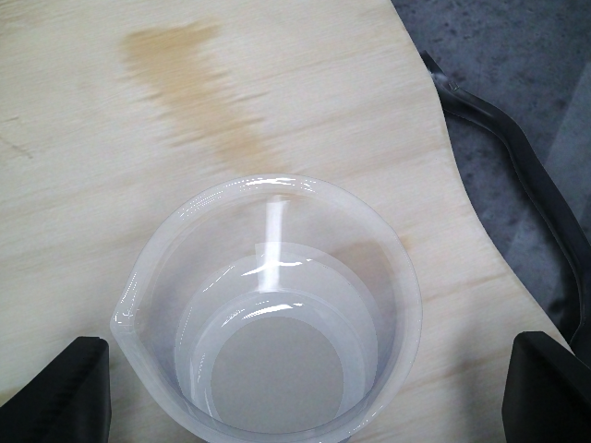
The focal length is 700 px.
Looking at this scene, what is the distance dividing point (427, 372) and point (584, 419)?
0.07 meters

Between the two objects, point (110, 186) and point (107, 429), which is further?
point (110, 186)

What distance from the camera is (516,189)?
21.6 cm

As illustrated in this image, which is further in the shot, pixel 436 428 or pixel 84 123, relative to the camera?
pixel 84 123

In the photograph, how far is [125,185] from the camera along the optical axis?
19.2 centimetres

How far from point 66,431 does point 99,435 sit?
1.8 cm

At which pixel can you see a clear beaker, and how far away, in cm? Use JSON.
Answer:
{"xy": [212, 338], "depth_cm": 14.4}

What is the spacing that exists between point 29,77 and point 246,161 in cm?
7.1

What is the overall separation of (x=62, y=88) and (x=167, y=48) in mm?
33

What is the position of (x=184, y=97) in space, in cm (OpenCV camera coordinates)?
(-3.3, -3.6, 20.5)

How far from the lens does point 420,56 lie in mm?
214

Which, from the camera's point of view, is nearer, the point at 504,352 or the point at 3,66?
the point at 504,352

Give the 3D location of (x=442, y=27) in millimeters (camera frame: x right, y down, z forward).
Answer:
(51, -68, 243)

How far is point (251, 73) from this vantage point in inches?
8.23

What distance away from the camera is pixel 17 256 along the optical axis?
183mm

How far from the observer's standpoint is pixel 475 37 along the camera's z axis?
9.51 inches

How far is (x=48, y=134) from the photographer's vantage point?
0.20 m

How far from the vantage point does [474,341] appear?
17.5cm
